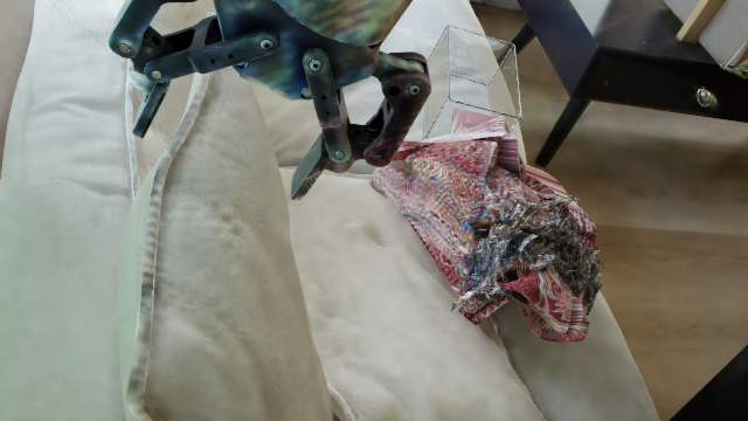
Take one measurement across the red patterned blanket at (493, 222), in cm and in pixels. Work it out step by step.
Physical size ≈ 32.4 cm
Edges: (437, 136), (571, 342)
Size in the image = √((571 - 437)² + (342 - 136)²) = 246 px
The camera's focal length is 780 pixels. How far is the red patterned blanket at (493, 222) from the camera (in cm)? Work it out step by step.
Depth = focal length × physical size / size in the image = 780 × 32.4 / 246 = 102.7 cm
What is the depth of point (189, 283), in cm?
40.8
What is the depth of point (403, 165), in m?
1.10
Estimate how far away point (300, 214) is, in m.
1.02
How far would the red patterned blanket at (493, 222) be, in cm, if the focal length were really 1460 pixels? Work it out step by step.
Depth = focal length × physical size / size in the image = 1460 × 32.4 / 246 = 192.3 cm
